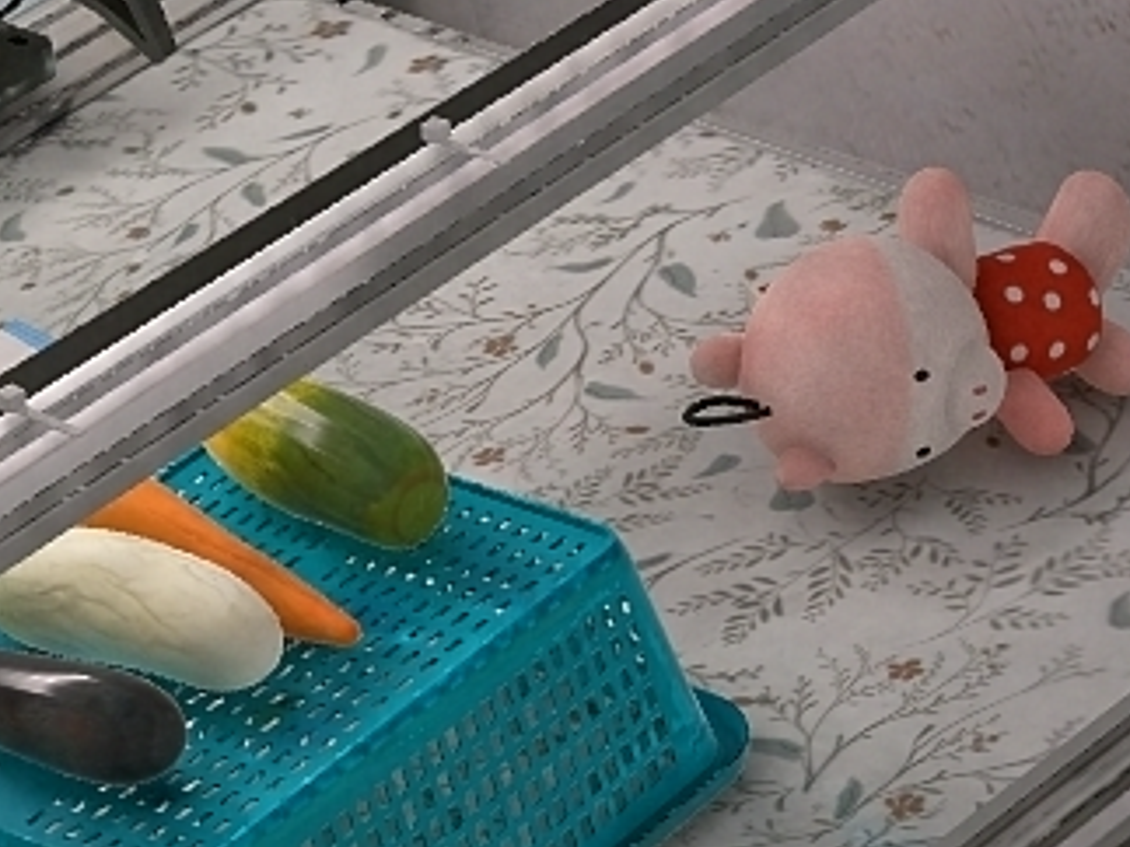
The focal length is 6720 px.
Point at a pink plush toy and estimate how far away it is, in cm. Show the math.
Position in the image: (911, 355)
Endpoints: (692, 354), (1101, 295)
Apparent size = sqrt((1101 - 692)**2 + (354 - 295)**2) = 413 px
Physical size ~ 17.7 cm
Depth = focal length * physical size / apparent size = 6720 * 17.7 / 413 = 288.0 cm
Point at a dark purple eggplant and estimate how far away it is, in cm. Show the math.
Position in the image: (89, 701)
Endpoints: (11, 752), (35, 655)
Apparent size = sqrt((35 - 11)**2 + (752 - 655)**2) = 100 px
Physical size ~ 3.6 cm
Depth = focal length * physical size / apparent size = 6720 * 3.6 / 100 = 241.9 cm
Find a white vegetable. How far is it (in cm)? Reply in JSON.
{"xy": [110, 575], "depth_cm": 249.0}
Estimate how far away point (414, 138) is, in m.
2.323
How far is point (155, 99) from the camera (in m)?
3.140
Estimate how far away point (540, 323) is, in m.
2.918
